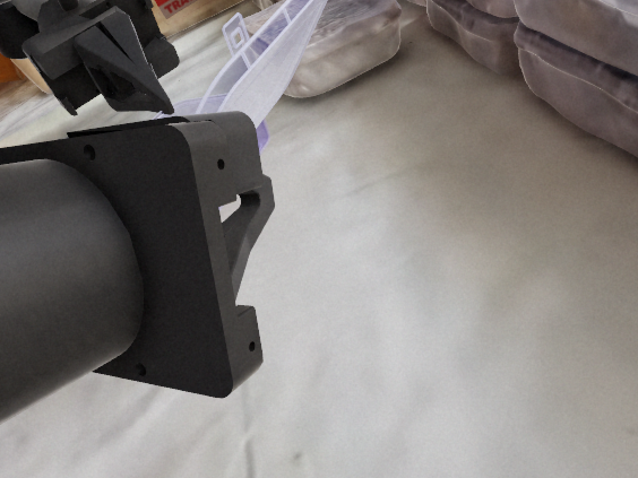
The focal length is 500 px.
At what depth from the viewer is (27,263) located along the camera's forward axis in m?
0.098

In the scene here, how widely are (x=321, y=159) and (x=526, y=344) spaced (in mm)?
176

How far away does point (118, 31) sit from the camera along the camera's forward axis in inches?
14.21

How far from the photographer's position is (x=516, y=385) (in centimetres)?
16.9

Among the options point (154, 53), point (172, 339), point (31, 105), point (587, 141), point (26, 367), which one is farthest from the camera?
point (31, 105)

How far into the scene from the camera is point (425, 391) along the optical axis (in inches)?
6.98

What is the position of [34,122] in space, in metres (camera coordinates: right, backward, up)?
(-0.295, -0.517, 0.121)

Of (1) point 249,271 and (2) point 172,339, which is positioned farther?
(1) point 249,271

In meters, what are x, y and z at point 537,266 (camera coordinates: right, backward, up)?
(0.088, -0.202, -0.011)

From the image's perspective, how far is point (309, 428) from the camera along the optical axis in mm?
182

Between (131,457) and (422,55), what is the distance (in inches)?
12.54

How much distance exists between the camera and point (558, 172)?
235 millimetres

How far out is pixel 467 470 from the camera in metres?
0.154

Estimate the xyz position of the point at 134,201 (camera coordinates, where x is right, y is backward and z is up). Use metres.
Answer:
(-0.043, -0.115, 0.009)

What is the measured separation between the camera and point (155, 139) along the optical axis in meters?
0.107

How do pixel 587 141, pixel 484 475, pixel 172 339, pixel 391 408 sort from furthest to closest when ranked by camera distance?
1. pixel 587 141
2. pixel 391 408
3. pixel 484 475
4. pixel 172 339

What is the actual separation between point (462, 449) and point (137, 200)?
0.124 meters

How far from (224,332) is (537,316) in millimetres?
125

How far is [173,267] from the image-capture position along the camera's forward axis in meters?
0.115

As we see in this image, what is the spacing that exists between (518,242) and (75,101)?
1.194ft

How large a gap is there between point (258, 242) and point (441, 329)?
0.118m

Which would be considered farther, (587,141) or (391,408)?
(587,141)

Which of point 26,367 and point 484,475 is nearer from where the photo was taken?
point 26,367
